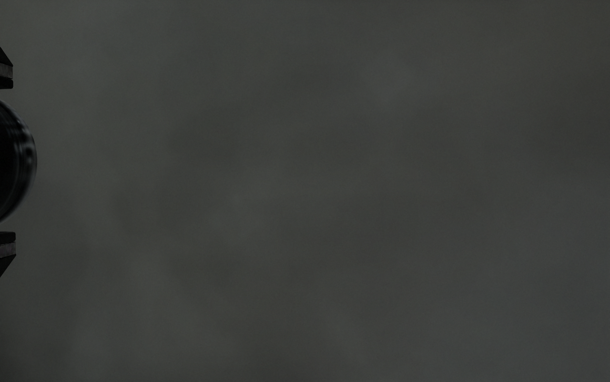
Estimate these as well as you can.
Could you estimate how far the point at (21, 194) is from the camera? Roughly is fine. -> 16 cm
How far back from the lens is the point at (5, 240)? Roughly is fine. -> 16 cm
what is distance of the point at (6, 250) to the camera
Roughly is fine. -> 16 cm
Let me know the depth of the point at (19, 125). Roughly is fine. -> 16 cm
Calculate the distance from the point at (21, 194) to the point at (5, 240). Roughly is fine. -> 1 cm
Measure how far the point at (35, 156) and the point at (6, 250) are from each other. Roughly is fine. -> 2 cm
